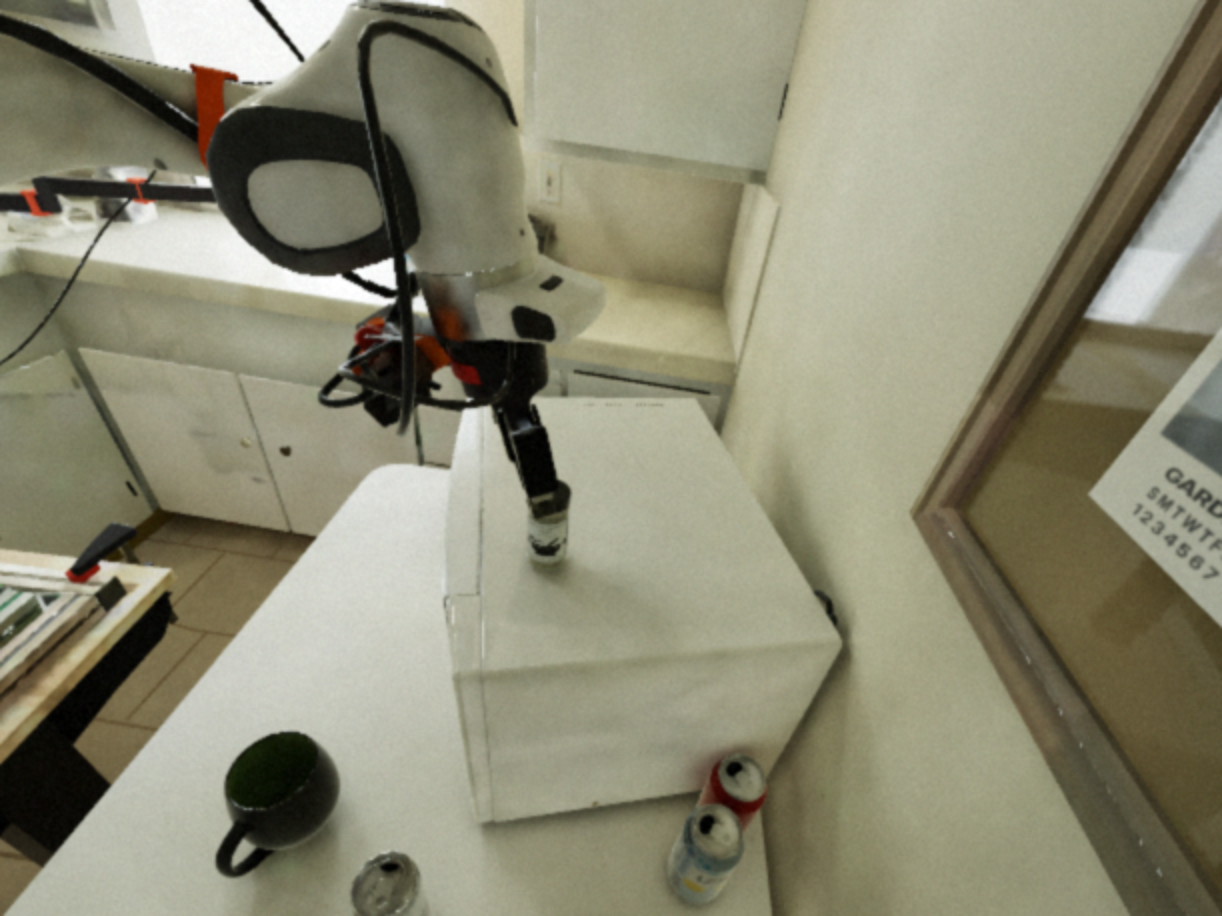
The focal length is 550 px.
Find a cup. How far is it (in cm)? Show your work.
Pixel: (271, 785)
Endpoints: (240, 752), (292, 845)
Size in the image = √((292 − 240)² + (845 − 752)²) = 107 px
Actual size ≈ 11.6 cm
Distance = focal length × actual size / size in the image = 550 × 11.6 / 107 = 59.6 cm
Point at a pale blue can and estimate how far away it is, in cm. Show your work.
Pixel: (721, 849)
Endpoints: (678, 839), (734, 867)
Size in the image = √((734 − 678)² + (867 − 839)²) = 63 px
Actual size ≈ 6.4 cm
Distance = focal length × actual size / size in the image = 550 × 6.4 / 63 = 55.9 cm
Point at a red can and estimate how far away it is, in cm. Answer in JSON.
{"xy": [727, 779], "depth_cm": 62.9}
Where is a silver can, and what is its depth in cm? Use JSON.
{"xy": [401, 903], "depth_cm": 47.6}
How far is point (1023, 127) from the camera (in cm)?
39.5
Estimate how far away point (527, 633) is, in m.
0.522
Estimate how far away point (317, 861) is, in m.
0.622
